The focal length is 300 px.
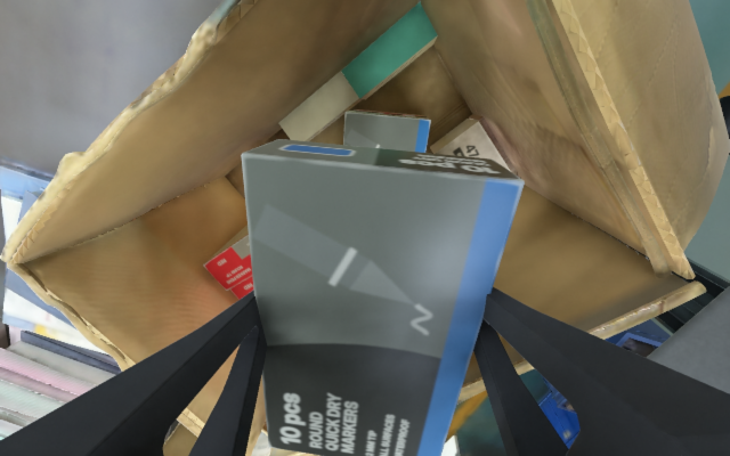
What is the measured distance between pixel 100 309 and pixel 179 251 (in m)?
0.092

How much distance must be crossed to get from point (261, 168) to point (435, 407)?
0.109 meters

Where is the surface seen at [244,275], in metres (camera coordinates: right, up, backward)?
(-0.115, -0.045, -0.286)

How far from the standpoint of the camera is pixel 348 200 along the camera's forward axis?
0.086 meters

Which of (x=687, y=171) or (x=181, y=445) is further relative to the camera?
(x=181, y=445)

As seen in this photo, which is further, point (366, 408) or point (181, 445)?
point (181, 445)

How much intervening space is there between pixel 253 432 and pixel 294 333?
0.648 ft

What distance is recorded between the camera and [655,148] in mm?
141

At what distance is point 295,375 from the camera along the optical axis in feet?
0.386

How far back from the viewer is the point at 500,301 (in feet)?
0.288

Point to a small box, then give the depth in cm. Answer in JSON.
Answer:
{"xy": [357, 73], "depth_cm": 29.8}

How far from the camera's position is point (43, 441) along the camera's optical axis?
46mm

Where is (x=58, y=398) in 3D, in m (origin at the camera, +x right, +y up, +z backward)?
(-0.497, -0.277, -0.487)

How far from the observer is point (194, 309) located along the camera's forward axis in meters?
0.262

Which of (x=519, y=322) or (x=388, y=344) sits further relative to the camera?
(x=388, y=344)

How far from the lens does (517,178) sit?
0.264 ft

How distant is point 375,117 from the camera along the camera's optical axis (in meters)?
0.271

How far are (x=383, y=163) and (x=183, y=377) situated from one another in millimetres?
70
